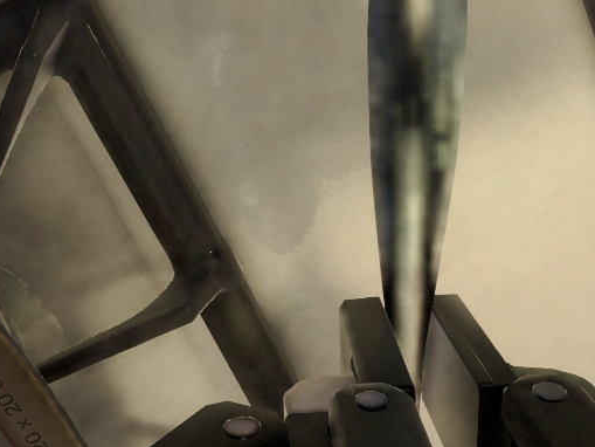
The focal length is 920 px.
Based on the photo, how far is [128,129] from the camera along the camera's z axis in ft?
0.95

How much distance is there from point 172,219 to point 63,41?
6.8cm

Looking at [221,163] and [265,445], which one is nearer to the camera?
[265,445]

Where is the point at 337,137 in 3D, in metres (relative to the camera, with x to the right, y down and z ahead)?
(0.013, -0.029, 0.307)

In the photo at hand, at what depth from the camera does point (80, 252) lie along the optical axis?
343mm

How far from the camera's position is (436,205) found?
15.1cm

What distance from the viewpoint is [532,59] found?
0.30 metres

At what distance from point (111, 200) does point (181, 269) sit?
1.72 inches

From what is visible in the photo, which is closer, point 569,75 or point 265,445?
point 265,445

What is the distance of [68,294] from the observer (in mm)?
349

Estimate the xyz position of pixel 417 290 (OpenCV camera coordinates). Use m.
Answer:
(0.021, 0.012, 0.160)

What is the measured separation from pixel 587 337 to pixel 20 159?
219mm

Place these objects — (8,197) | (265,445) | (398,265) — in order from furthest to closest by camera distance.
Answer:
(8,197)
(398,265)
(265,445)

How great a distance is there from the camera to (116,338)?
0.964 ft

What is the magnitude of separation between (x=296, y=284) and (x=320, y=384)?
18.5 centimetres

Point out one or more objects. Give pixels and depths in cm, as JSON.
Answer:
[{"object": "silver spoon", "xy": [400, 45], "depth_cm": 13.7}]

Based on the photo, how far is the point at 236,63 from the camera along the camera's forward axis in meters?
0.29

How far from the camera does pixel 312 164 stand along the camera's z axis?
0.31 metres
